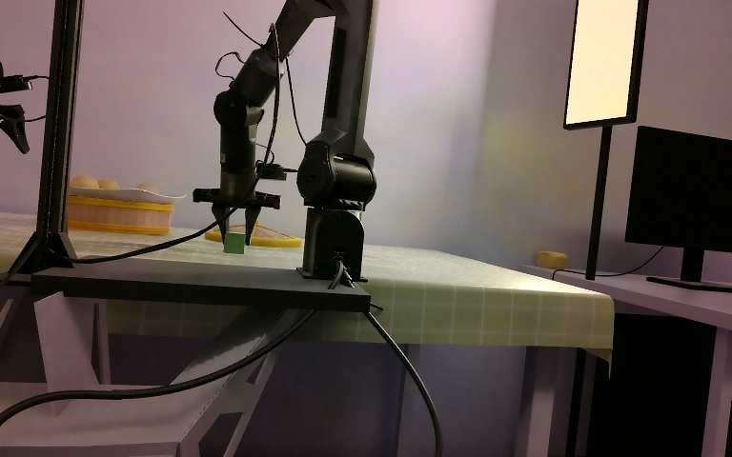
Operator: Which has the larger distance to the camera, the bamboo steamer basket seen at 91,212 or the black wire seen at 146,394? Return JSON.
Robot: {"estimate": "bamboo steamer basket"}
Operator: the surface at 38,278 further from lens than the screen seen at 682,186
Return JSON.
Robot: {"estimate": false}
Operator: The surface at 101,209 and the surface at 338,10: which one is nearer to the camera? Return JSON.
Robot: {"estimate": "surface at 338,10"}
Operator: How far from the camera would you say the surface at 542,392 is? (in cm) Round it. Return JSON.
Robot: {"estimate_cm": 84}
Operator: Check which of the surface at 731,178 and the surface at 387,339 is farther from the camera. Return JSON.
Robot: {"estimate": "surface at 731,178"}
